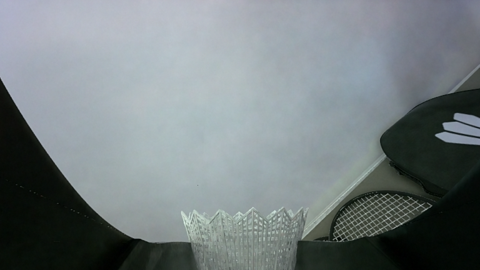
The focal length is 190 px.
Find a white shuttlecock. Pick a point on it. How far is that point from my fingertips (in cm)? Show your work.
Where the fingertips would meet: pixel (245, 240), depth ≈ 10.0 cm
White shuttlecock: pixel (299, 226), depth ≈ 8.2 cm
Forward = object depth - fingertip depth = 8.2 - 10.0 = -1.8 cm
Right of the fingertips ≈ 2.4 cm
Down from the fingertips ≈ -1.6 cm
Total distance = √(forward² + right² + down²) = √((-1.8)² + 2.4² + (-1.6)²) = 3.4 cm
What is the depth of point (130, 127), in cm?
36.9
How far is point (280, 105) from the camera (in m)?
0.400
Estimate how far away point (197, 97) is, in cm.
37.5
